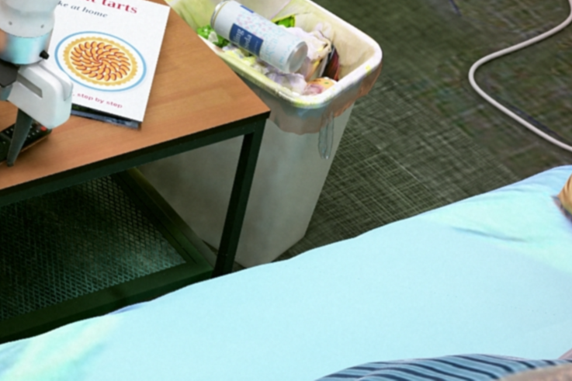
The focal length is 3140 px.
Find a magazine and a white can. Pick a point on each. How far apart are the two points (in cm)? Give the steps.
Magazine: at (131, 123), depth: about 444.9 cm
White can: at (273, 49), depth: about 480.0 cm
Gap across the image: about 23.7 cm
Depth gap = 480.0 - 444.9 = 35.1 cm
Distance = sqrt(gap across the image^2 + depth gap^2) = sqrt(23.7^2 + 35.1^2) = 42.4 cm
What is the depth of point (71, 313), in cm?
462.0
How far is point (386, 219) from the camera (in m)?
5.134
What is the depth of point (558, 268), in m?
4.436
